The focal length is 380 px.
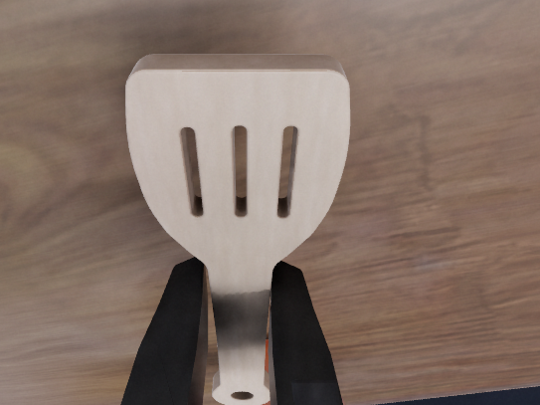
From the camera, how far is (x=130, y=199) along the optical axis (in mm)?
153

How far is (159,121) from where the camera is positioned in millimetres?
66

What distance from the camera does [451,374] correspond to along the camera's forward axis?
0.276 m

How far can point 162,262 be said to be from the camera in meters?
0.182

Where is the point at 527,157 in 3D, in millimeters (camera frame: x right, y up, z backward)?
(97, 17, -146)

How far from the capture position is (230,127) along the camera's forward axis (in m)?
0.068

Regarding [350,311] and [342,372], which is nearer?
[350,311]

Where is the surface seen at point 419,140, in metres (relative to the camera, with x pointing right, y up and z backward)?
(0.054, 0.023, -0.139)

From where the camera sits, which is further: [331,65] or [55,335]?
[55,335]

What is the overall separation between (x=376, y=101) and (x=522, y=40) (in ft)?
0.147

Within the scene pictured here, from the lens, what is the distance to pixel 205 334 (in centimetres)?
11.0

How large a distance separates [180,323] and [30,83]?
0.092 metres

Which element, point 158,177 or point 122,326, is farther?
point 122,326

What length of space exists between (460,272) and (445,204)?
5.2cm

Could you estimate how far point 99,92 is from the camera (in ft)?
0.393

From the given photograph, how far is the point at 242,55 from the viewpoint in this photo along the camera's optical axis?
0.064 meters

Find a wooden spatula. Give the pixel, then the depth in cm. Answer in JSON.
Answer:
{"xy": [270, 97], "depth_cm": 6.4}

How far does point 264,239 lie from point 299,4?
0.222ft
